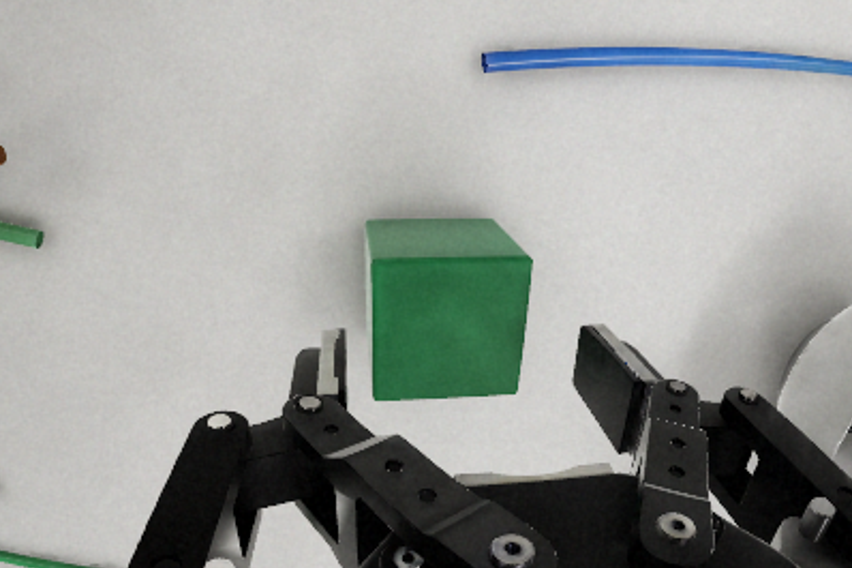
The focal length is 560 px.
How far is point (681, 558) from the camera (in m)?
0.064
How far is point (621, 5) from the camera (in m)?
0.173
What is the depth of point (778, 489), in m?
0.092
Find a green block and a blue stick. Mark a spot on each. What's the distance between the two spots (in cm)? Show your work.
Green block: pixel (461, 309), depth ≈ 17.0 cm
Blue stick: pixel (666, 54), depth ≈ 17.3 cm
Gap in the image plane ≈ 12.9 cm
Depth gap = 17.3 − 17.0 = 0.3 cm
Total distance = √(gap in the image plane² + depth gap²) = √(12.9² + 0.3²) = 12.9 cm
